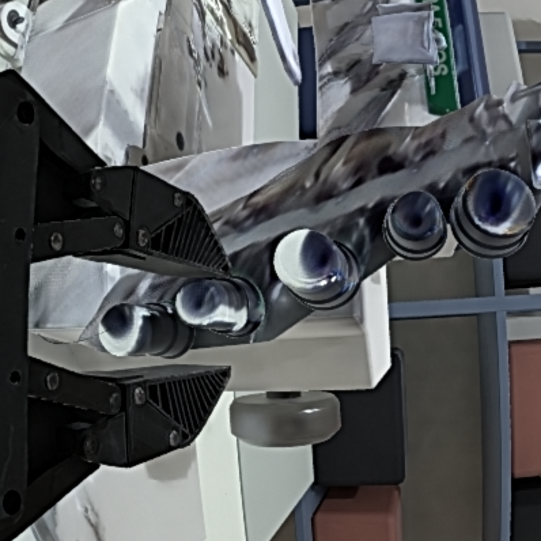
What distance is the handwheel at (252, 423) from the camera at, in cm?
About 35.3 cm.
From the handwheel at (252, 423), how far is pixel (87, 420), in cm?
24.2 cm or so.
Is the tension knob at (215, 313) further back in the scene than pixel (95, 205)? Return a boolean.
True
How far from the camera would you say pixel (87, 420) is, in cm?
It's about 12.5 cm away.
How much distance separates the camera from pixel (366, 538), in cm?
Around 112.3 cm.
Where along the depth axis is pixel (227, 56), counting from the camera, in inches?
18.3 in.
